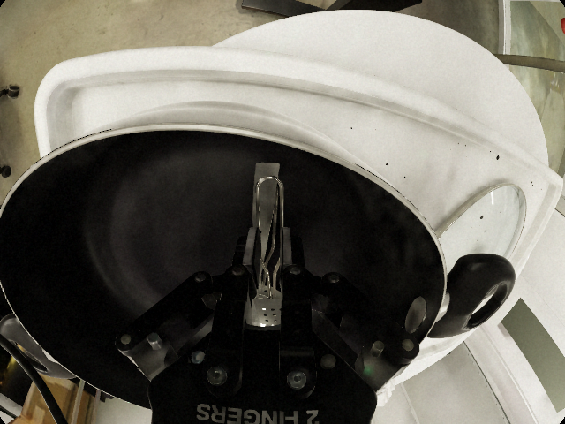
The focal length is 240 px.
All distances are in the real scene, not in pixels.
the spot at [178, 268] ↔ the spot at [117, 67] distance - 158 mm
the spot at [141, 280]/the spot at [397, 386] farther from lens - the spot at [397, 386]
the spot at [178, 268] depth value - 188 mm
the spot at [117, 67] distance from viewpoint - 90 mm
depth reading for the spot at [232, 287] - 107 mm
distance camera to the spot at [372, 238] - 168 mm
